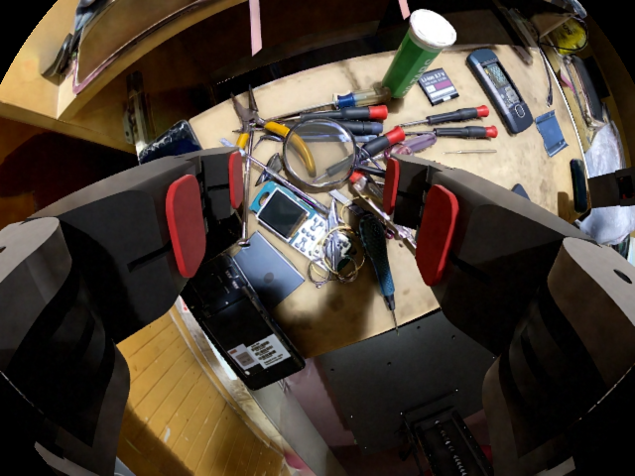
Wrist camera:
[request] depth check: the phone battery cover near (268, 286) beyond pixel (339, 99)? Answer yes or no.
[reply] yes
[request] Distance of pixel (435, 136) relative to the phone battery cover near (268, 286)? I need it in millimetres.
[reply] 222
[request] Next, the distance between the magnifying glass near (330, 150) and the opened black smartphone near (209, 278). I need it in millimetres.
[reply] 160
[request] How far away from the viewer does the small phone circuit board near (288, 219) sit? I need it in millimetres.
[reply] 217
